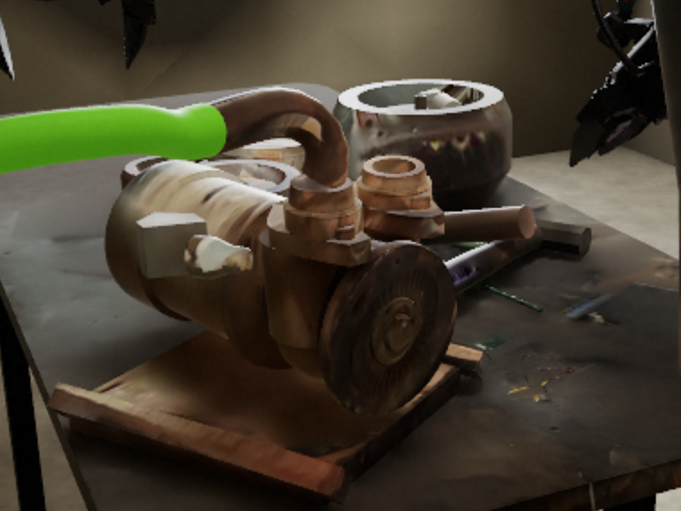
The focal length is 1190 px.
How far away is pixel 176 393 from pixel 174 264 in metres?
0.12

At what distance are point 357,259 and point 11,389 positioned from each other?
131.0 centimetres

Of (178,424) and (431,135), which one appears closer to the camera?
(178,424)

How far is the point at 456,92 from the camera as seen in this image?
1502 millimetres

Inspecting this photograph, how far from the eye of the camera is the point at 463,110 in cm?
136.5

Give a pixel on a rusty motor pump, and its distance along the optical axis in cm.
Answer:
[275,373], 97.1 cm

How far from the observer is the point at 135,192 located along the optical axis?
1001 mm

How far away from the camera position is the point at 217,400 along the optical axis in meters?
0.93

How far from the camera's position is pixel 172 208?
96.7cm

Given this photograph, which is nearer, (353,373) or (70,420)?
(353,373)

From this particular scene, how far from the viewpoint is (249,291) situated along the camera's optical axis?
2.919 ft

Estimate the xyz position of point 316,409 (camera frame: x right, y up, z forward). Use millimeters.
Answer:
(-19, -118, 912)

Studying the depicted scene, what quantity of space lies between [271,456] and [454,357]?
0.723 feet

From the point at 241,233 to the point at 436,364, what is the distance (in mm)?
177

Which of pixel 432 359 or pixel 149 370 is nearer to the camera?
pixel 432 359

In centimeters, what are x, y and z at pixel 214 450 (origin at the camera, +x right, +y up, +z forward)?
(-8.9, -13.7, 84.3)

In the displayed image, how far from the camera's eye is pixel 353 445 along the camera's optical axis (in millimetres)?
861

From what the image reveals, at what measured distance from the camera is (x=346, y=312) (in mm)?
809
